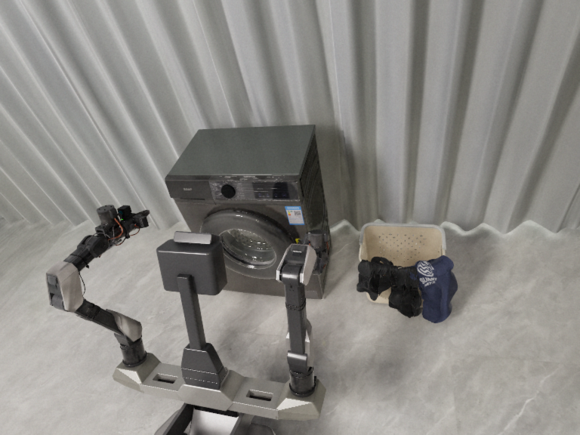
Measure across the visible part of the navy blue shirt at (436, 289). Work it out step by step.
True size ~ 16.1 cm
Edge pixels: (421, 293), (457, 285)
Apparent size = sqrt((457 - 421)**2 + (293 - 285)**2) = 37 px
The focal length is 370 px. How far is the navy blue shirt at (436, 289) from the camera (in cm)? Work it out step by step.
Depth = focal length * true size / apparent size = 370 * 16.1 / 37 = 161.0 cm
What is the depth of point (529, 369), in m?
1.588
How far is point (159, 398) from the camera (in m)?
1.795
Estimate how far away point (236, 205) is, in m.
1.584
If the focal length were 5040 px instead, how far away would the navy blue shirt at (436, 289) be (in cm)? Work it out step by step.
Depth = focal length * true size / apparent size = 5040 * 16.1 / 37 = 2193.1 cm
